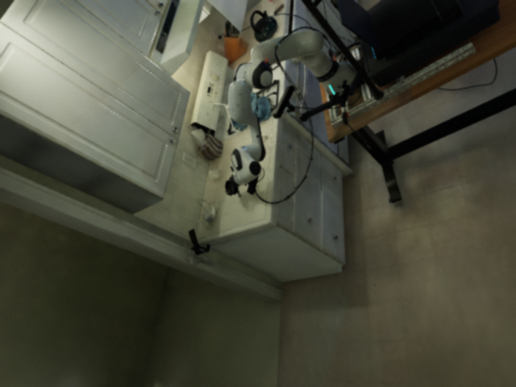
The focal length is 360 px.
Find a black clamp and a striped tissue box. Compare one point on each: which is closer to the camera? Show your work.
Black clamp: at (197, 248), depth ~ 216.5 cm
Striped tissue box: at (214, 145), depth ~ 250.3 cm
Depths: 216.5 < 250.3
Closer: black clamp
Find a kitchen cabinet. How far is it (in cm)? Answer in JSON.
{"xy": [329, 181], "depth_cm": 258.6}
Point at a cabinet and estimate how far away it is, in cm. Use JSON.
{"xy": [36, 79], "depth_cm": 149.7}
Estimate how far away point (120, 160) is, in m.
1.70
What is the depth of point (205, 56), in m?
2.92
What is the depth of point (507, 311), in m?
1.83
